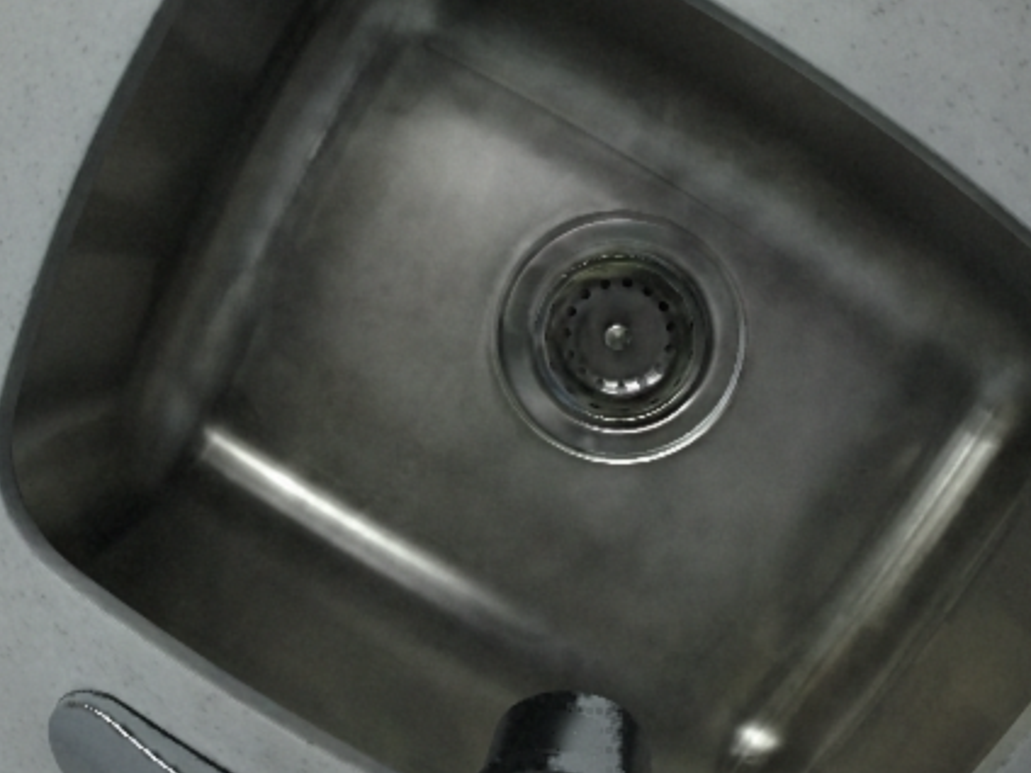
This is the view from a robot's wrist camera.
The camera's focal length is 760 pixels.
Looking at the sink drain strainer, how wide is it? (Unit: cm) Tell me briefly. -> My estimate is 8.1 cm.
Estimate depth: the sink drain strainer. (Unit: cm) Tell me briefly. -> 38.6 cm.
